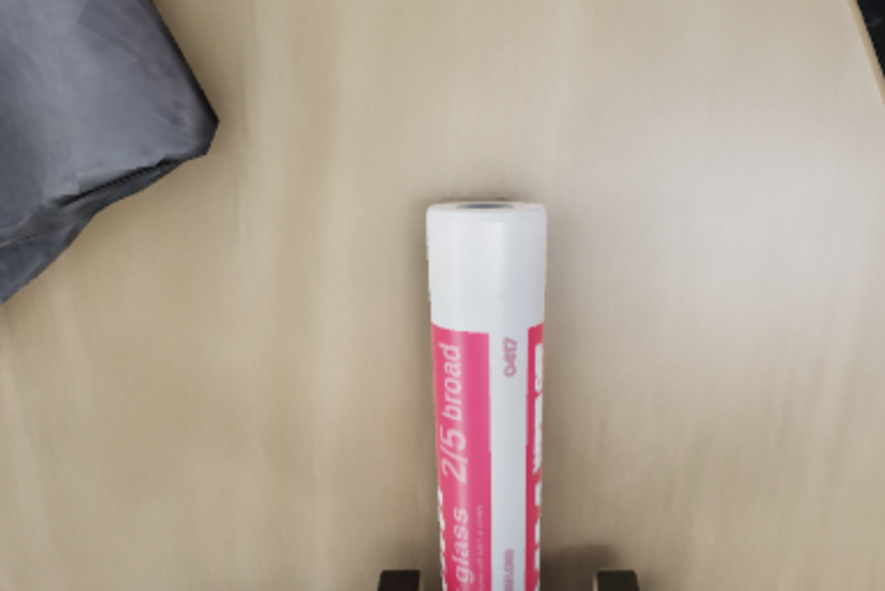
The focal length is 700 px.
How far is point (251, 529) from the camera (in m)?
0.133
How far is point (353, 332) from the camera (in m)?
0.122
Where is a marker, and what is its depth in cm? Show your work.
Location: (476, 548)
Opposite edges: (437, 467), (542, 467)
Size in pixels = 542 - 437 = 105 px
True size: about 1.7 cm
Distance = focal length * true size / size in pixels = 700 * 1.7 / 105 = 11.3 cm
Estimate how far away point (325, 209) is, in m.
0.116
